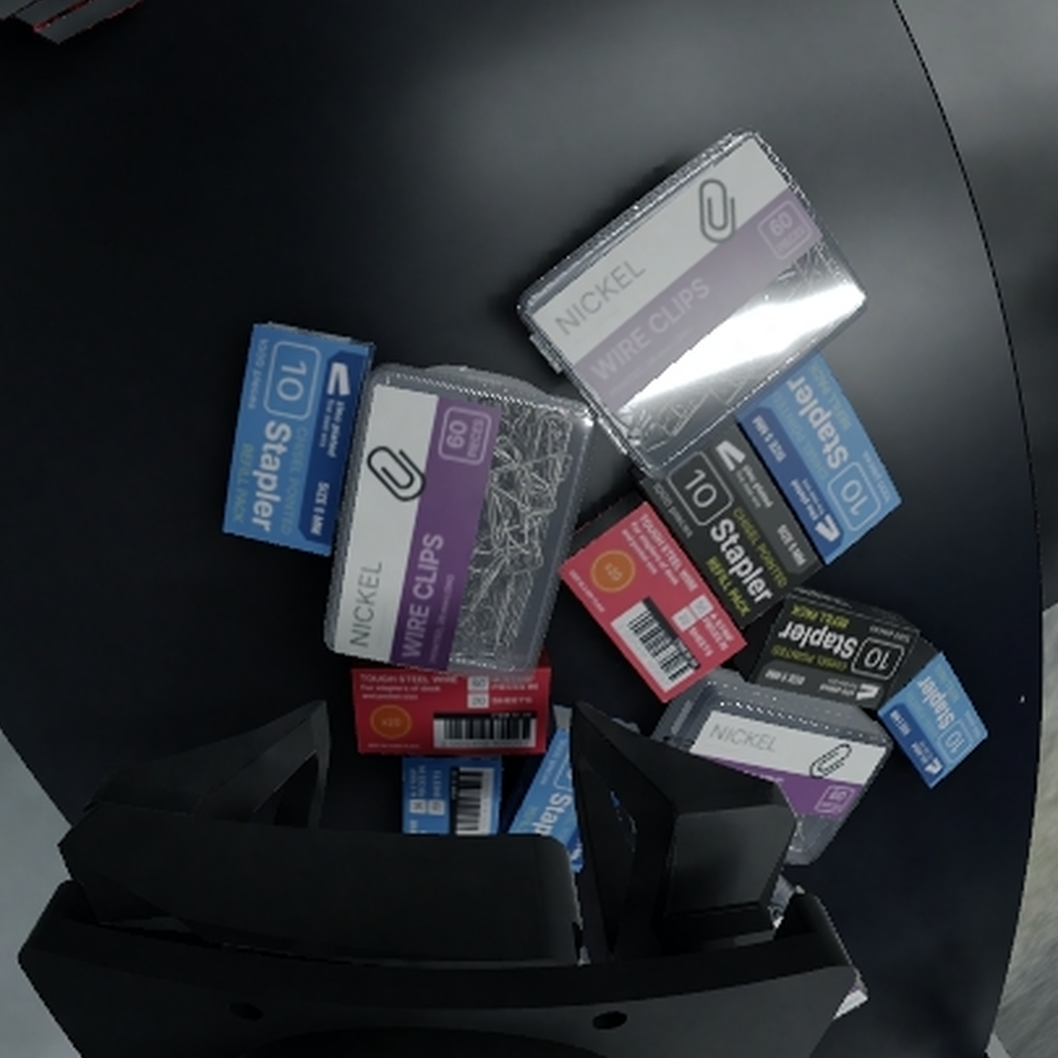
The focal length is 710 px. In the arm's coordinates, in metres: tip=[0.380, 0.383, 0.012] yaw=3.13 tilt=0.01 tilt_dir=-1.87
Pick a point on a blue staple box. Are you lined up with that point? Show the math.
Blue staple box: at (839, 468)
Going straight down, the gripper lands at: (449, 701)
Gap right in the picture ≈ 0.097 m
Gap up in the picture ≈ 0.061 m
Picture right, in the arm's axes = (cos(yaw), sin(yaw)) = (cos(3.13), sin(3.13)) = (-1.000, 0.012)
Picture up, in the arm's axes = (-sin(yaw), cos(yaw)) = (-0.012, -1.000)
Move = gap right × picture right + gap up × picture up = 0.097 × (-1.000, 0.012) + 0.061 × (-0.012, -1.000) = (-0.098, -0.060) m
Goal = tip + move = (0.380, 0.383) + (-0.098, -0.060) = (0.282, 0.323) m
Distance to move = √((-0.098)² + (-0.060)²) = 0.115 m
Lined up (within 0.02 m)? 0.115 ≥ 0.02, so no
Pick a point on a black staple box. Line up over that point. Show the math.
Black staple box: at (803, 643)
Going straight down, the gripper lands at: (449, 701)
Gap right in the picture ≈ 0.095 m
Gap up in the picture ≈ 0.013 m
Picture right, in the arm's axes = (cos(yaw), sin(yaw)) = (cos(3.13), sin(3.13)) = (-1.000, 0.012)
Picture up, in the arm's axes = (-sin(yaw), cos(yaw)) = (-0.012, -1.000)
Move = gap right × picture right + gap up × picture up = 0.095 × (-1.000, 0.012) + 0.013 × (-0.012, -1.000) = (-0.095, -0.012) m
Goal = tip + move = (0.380, 0.383) + (-0.095, -0.012) = (0.285, 0.371) m
Distance to move = √((-0.095)² + (-0.012)²) = 0.096 m
Lined up before moving (within 0.02 m)? 0.096 ≥ 0.02, so no
